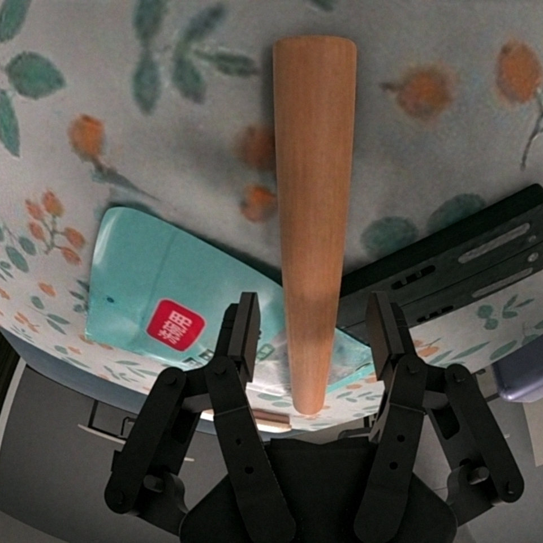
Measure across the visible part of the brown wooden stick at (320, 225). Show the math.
True size ~ 2.5 cm
Edges: (279, 225), (346, 225)
Size in the image = 346 - 279 = 67 px
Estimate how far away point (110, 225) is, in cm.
13.2
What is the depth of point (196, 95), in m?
0.09
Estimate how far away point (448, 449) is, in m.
0.08
